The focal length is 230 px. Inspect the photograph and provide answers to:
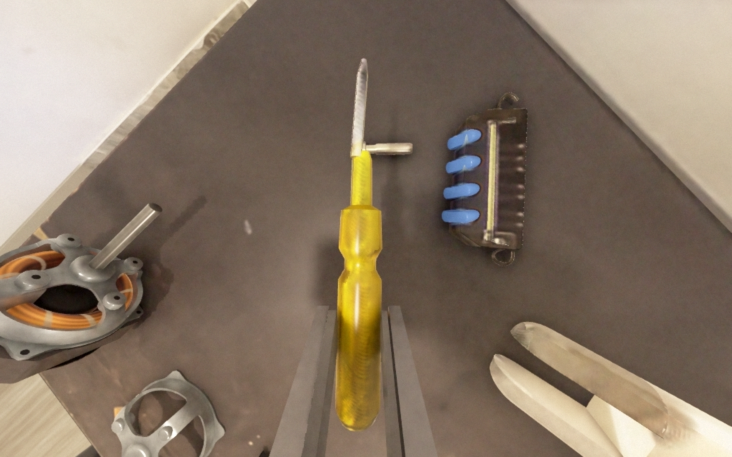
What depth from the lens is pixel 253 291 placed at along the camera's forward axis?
0.587ft

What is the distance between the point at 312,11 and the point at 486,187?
176 mm

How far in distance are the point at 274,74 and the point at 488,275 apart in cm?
21.3

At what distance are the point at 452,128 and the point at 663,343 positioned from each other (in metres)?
0.20

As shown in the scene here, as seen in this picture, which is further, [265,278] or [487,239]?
[265,278]

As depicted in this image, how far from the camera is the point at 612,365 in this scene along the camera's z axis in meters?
0.12

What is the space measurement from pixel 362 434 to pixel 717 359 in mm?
238

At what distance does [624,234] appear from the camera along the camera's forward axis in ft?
0.50

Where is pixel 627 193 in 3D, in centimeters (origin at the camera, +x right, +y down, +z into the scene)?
(17.1, -2.3, 15.3)

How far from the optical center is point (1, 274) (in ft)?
0.43

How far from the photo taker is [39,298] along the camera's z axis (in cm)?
13.8

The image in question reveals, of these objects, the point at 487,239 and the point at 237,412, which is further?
the point at 237,412

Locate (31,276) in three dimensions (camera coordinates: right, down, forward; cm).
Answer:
(-18.0, 2.6, 12.6)

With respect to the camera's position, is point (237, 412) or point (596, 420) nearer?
point (596, 420)

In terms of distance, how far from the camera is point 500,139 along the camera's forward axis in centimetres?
14.3

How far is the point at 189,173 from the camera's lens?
18.2 centimetres

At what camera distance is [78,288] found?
0.497 ft
